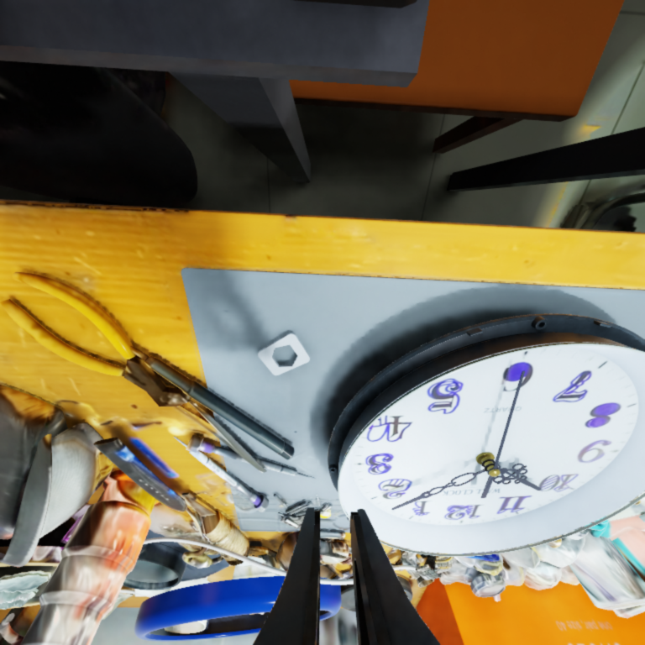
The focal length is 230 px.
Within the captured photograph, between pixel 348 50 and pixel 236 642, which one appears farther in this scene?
pixel 236 642

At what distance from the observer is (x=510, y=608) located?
0.286 m

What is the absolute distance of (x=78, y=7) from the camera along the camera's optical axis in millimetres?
80

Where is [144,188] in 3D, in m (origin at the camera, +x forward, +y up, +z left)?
(0.508, 0.290, 0.385)

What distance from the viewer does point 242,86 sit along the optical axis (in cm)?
16.0

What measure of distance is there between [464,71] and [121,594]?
38.94 inches

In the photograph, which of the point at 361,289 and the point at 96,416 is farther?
the point at 96,416

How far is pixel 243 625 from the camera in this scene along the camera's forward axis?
0.369 m

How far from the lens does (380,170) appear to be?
0.857m

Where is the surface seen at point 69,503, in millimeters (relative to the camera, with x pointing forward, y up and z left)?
(178, -137, 192)

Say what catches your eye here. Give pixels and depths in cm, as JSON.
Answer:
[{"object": "yellow handled cutters", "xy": [146, 382], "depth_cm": 16.6}, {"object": "white wall clock", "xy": [422, 454], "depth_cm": 14.9}]

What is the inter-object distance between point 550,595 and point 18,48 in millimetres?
634

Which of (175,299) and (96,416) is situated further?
(96,416)

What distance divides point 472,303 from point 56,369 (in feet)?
0.956

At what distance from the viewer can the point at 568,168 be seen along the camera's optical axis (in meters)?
0.450

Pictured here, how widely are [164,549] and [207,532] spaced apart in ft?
0.335

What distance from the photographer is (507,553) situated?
0.274 meters

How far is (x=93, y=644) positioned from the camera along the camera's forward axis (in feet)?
1.173
